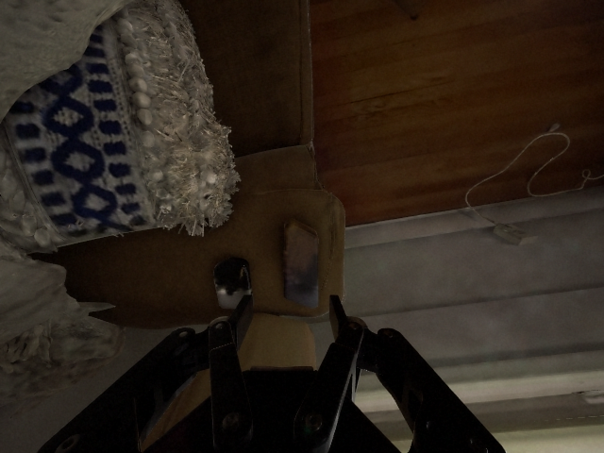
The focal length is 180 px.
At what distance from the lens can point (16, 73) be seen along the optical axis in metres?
0.16

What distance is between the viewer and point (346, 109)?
78.3 centimetres

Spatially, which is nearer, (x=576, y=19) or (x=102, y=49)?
(x=102, y=49)

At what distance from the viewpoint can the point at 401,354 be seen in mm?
88

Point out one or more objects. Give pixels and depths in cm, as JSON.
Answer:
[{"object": "dark flat slab", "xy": [295, 249], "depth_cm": 22.4}]

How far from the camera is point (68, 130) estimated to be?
7.22 inches

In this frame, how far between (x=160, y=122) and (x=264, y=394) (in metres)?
0.28

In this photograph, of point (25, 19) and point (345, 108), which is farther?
point (345, 108)

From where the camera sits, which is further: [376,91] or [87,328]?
[376,91]

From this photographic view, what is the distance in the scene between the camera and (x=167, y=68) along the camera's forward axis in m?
0.23

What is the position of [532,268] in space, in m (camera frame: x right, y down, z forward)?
(0.764, 0.139, 0.605)

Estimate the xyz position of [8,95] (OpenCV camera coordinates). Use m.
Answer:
(-0.251, -0.112, 0.156)

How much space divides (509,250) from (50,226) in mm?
1166

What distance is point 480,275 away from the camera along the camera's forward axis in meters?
0.62

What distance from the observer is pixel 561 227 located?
74.8 centimetres

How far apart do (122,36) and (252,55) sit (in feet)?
0.67

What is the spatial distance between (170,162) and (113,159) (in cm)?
5.1

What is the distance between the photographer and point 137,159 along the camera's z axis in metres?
0.21
